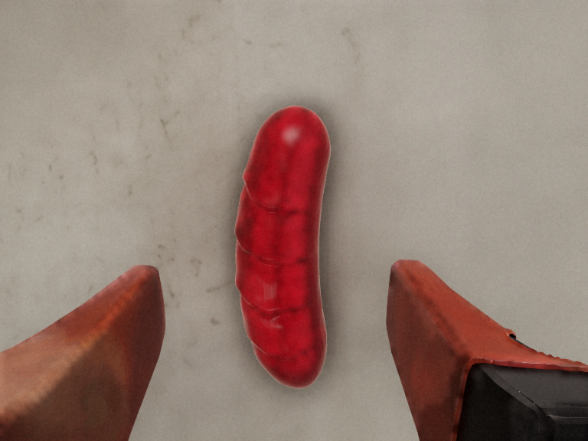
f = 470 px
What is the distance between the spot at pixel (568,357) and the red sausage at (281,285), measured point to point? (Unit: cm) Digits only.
12.0

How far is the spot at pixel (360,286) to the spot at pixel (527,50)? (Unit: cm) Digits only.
10.6

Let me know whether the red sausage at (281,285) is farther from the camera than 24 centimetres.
No

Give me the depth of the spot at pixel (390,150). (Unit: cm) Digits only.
17.3

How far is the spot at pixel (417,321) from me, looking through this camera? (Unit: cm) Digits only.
10.1

